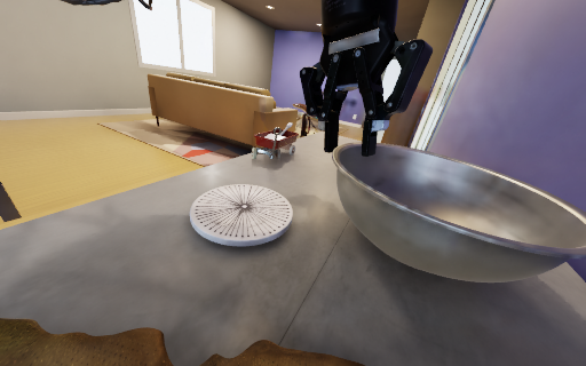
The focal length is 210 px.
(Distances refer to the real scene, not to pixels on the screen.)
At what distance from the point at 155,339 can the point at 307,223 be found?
162 millimetres

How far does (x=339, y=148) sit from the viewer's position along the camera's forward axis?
0.224m

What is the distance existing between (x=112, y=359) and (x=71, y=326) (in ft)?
0.249

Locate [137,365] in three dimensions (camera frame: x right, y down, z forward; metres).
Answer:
(-0.050, 0.059, 0.067)

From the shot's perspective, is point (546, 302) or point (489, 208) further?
point (489, 208)

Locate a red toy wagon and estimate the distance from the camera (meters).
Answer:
[268, 146], 0.348 meters

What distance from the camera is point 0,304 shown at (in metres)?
0.114

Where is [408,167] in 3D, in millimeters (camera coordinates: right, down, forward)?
(154, -21, 277)

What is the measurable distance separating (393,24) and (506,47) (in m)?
0.758

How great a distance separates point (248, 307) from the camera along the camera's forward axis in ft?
0.435

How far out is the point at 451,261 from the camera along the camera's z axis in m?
0.128

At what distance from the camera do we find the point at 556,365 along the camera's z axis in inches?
5.03

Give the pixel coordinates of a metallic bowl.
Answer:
(388,187)

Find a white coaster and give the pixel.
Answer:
[230,212]

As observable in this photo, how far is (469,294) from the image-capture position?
167mm

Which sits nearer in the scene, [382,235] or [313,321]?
[313,321]

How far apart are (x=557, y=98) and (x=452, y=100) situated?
0.954 meters

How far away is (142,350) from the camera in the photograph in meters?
0.070

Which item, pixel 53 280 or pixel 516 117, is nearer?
pixel 53 280

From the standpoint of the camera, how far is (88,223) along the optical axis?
0.579ft
